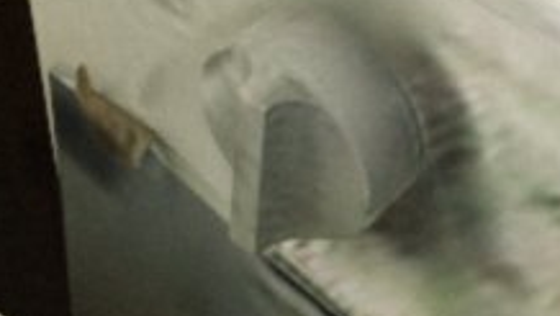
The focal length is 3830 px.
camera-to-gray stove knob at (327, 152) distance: 62 centimetres
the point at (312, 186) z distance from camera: 63 centimetres
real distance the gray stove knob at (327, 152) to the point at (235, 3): 4 centimetres
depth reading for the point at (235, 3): 65 centimetres
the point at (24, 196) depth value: 74 centimetres
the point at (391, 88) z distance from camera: 62 centimetres
